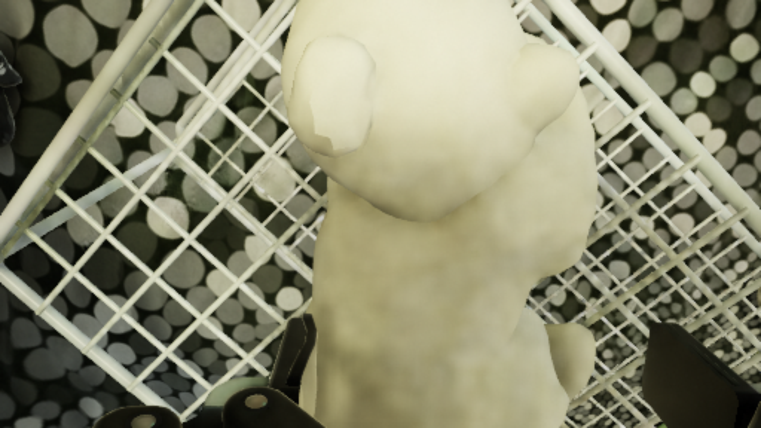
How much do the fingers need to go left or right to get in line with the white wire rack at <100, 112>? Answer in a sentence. The lateral offset of the white wire rack at <100, 112> from the gripper fingertips is 0.135 m to the left.
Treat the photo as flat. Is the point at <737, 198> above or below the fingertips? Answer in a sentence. The point at <737, 198> appears above the fingertips in the photo.
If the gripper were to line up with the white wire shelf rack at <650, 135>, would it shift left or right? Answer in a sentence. Relative to the end effector, the white wire shelf rack at <650, 135> falls on the right.
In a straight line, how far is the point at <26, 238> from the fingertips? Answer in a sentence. Distance from the claw tips to the point at <26, 238> is estimated at 0.220 m.
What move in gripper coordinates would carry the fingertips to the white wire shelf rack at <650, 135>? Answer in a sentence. The hand-frame displacement from the fingertips to the white wire shelf rack at <650, 135> is 0.156 m to the right, 0.023 m up and 0.239 m forward.
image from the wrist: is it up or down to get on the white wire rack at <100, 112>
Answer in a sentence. To aim directly at the white wire rack at <100, 112>, the end effector must shift, in its own camera frame, up.
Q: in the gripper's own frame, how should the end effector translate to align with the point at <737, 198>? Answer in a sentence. For a straight-on approach to the point at <737, 198>, shift the end effector 0.102 m to the right and 0.026 m up.
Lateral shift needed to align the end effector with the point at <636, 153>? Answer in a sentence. Measured left/right from the fingertips, the point at <636, 153> sits 0.213 m to the right.
